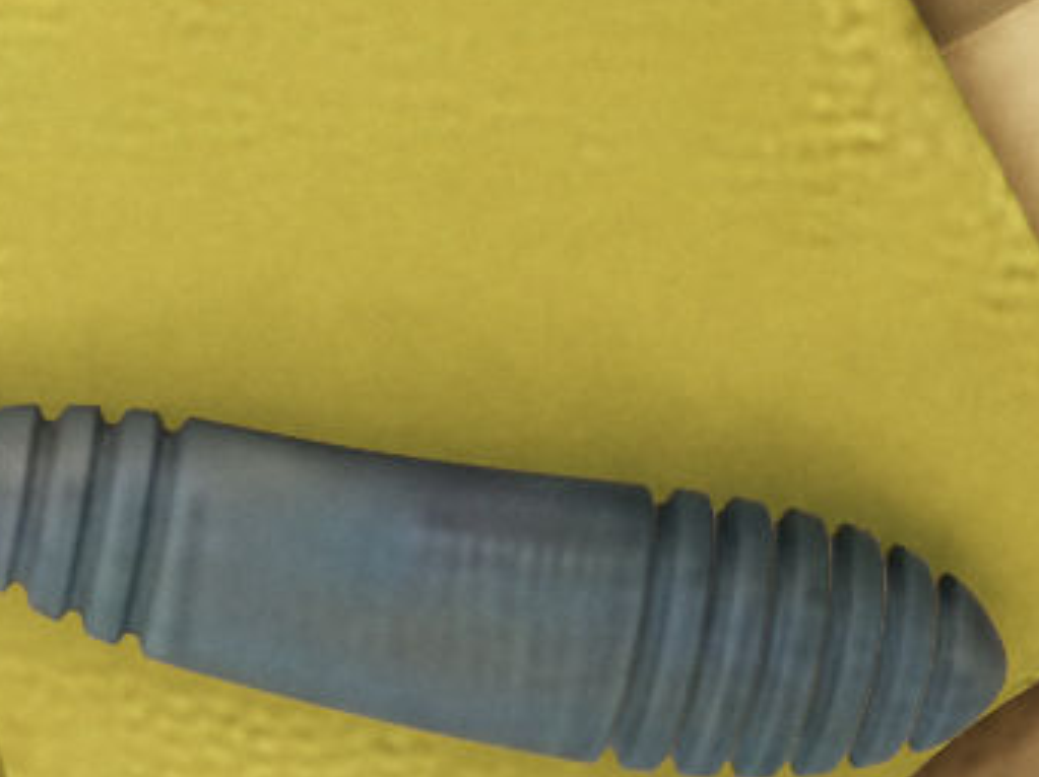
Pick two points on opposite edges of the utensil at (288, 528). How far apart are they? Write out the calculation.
Physical size ≈ 1.9 cm
Opposite edges: (252, 688), (309, 439)
Apparent size = √((309 − 252)² + (688 − 439)²) = 255 px
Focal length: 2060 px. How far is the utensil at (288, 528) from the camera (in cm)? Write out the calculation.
Distance from the camera = focal length × physical size ÷ apparent size = 2060 × 1.9 ÷ 255 = 15.3 cm
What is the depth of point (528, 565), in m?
0.15
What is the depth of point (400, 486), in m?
0.15
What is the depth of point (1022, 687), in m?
0.17
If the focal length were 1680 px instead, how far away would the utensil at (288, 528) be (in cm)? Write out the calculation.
Distance from the camera = focal length × physical size ÷ apparent size = 1680 × 1.9 ÷ 255 = 12.5 cm
